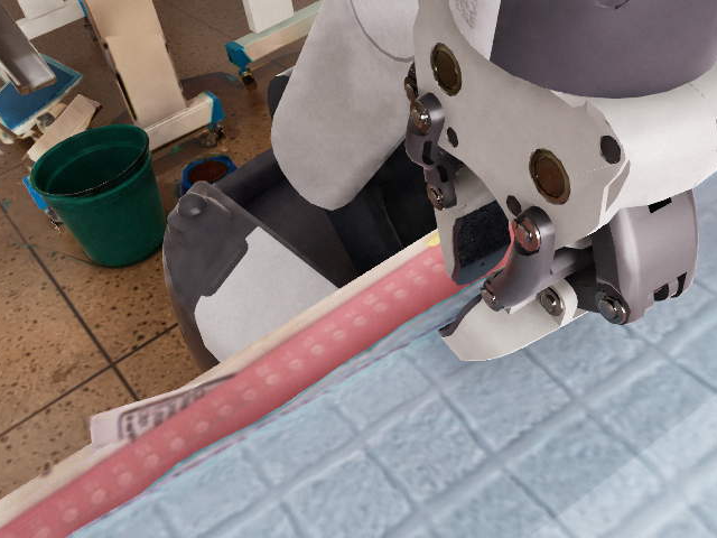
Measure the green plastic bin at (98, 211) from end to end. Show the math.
Actual size: about 29.3 cm
Opposite edges: (83, 131), (111, 265)
Apparent size = sqrt((111 - 83)^2 + (265 - 131)^2) = 137 px
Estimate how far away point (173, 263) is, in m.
0.979
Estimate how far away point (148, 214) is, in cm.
146.6
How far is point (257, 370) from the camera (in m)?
0.262
